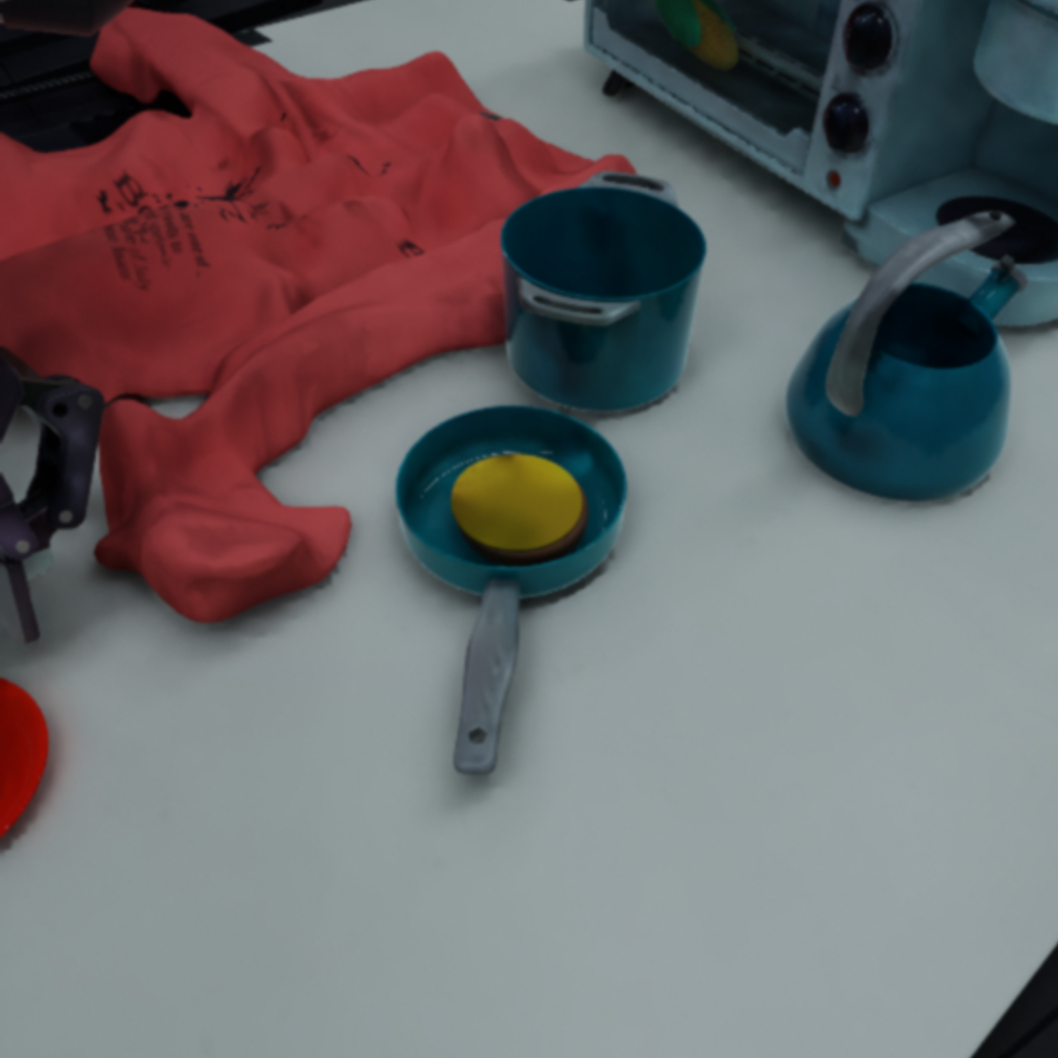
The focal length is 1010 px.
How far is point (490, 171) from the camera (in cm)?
67.5
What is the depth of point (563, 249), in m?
0.61
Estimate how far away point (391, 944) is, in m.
0.37
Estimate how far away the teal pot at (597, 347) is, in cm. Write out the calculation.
Actual size ≈ 10.6 cm
Edge pixels: (503, 290), (699, 290)
Apparent size = 699 - 503 = 196 px
Depth = focal length * actual size / apparent size = 1010 * 10.6 / 196 = 54.6 cm
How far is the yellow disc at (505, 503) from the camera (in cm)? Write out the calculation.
Actual size ≈ 6.4 cm
Edge pixels: (451, 503), (581, 503)
Apparent size = 581 - 451 = 130 px
Depth = focal length * actual size / apparent size = 1010 * 6.4 / 130 = 49.7 cm
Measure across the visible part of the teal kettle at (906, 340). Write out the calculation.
Actual size ≈ 13.6 cm
Edge pixels: (885, 497), (921, 233)
Apparent size = sqrt((921 - 885)^2 + (497 - 233)^2) = 266 px
